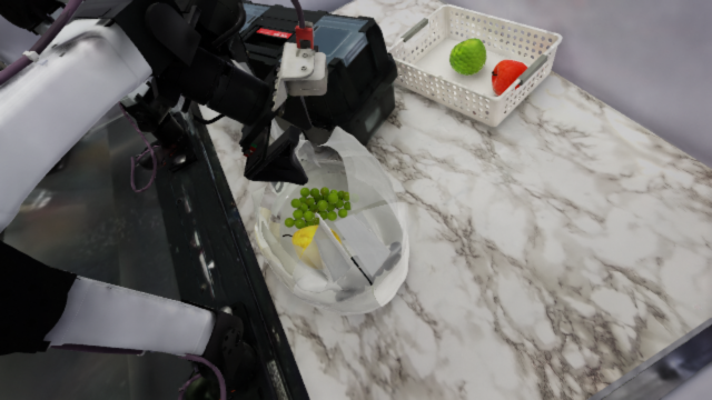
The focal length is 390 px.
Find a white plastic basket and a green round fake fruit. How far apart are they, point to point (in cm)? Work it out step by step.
White plastic basket: at (422, 76), depth ~ 79.3 cm
Green round fake fruit: at (471, 49), depth ~ 79.4 cm
Difference across the image ~ 11.5 cm
Depth difference = 79.4 - 79.3 = 0.1 cm
Total distance = sqrt(difference across the image**2 + depth difference**2) = sqrt(11.5**2 + 0.1**2) = 11.5 cm
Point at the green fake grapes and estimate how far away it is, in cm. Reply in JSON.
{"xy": [302, 210], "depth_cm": 68.2}
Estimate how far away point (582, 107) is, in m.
0.729
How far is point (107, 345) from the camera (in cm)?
35.7
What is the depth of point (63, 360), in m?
0.687
